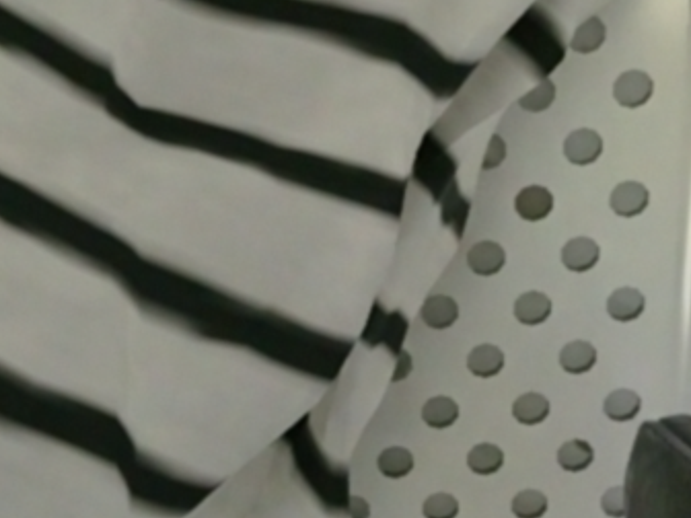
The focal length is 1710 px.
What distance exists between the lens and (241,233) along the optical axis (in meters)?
0.196

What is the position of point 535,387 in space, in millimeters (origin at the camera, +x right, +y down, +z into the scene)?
(30, 20, 277)

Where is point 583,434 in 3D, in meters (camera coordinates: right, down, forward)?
(0.038, 0.028, 0.281)

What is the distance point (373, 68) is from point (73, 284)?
0.043 meters

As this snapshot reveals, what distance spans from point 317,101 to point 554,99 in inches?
2.72

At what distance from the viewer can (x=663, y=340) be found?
27.6 centimetres

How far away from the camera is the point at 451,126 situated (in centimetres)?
22.6

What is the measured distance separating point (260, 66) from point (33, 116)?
0.027 meters

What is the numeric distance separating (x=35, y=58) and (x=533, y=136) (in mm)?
95

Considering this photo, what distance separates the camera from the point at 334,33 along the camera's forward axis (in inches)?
7.75

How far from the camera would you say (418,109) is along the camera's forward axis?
20.3 cm

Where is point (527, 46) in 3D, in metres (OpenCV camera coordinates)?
(0.024, -0.028, 0.227)

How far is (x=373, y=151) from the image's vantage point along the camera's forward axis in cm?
20.0

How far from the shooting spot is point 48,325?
0.616 ft

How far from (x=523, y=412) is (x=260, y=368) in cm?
9.6

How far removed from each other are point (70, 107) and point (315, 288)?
35mm

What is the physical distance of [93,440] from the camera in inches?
7.44

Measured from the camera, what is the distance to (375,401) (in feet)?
0.792
